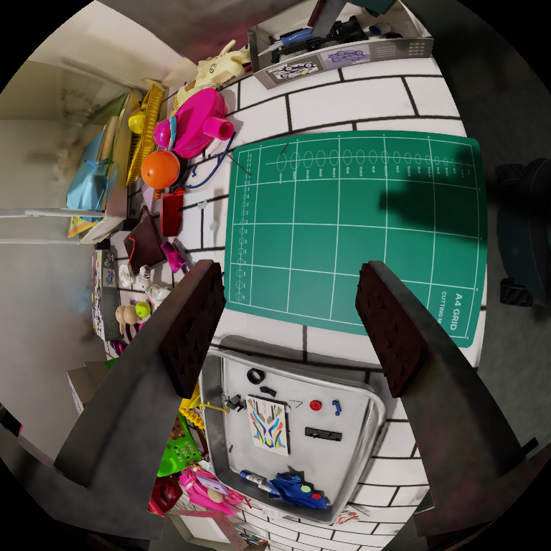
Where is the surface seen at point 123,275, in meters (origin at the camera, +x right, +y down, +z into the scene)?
(-0.309, -0.001, 0.389)

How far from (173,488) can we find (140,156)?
891 millimetres

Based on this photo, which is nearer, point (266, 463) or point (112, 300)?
point (266, 463)

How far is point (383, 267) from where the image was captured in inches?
2.54

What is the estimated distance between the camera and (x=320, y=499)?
24.1 centimetres

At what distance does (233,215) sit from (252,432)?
12.63 inches

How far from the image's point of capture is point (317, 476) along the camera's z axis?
0.823 ft

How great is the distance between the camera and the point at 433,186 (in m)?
0.174

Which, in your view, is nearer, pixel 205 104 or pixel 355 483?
pixel 355 483

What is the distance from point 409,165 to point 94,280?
26.99 inches

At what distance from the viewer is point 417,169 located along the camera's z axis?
18.0cm

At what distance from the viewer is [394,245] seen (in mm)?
199

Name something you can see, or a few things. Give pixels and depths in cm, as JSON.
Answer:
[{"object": "pink rounded container", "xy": [208, 107], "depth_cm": 24.9}, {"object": "colorful decal sheet", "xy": [261, 420], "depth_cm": 28.0}]

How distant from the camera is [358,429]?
0.732 feet

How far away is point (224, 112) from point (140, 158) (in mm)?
192

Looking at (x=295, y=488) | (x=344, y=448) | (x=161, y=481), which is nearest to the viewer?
(x=344, y=448)

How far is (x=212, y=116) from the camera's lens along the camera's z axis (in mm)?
247

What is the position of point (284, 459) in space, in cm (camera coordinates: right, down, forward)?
(1.4, 28.9, 27.5)
